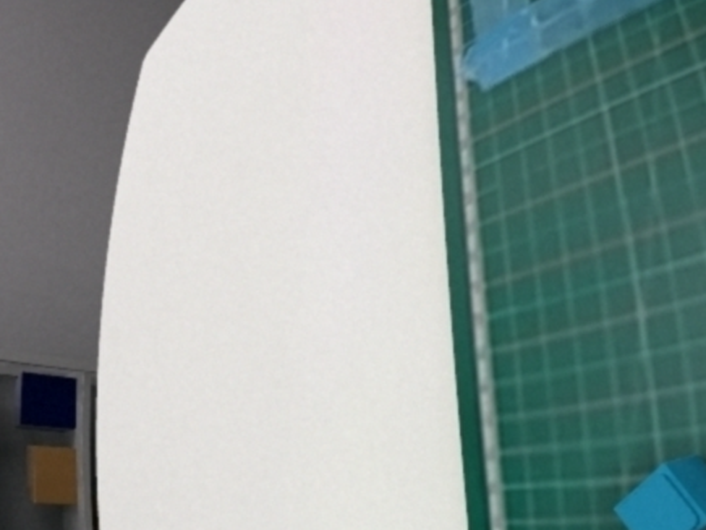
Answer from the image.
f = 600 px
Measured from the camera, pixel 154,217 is 18.9 inches away.
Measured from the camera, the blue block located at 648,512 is 4.0 inches away.
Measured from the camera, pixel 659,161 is 5.4 inches away.
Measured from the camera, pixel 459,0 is 8.4 inches away.
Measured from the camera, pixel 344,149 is 10.3 inches away.
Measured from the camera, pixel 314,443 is 9.5 inches away.
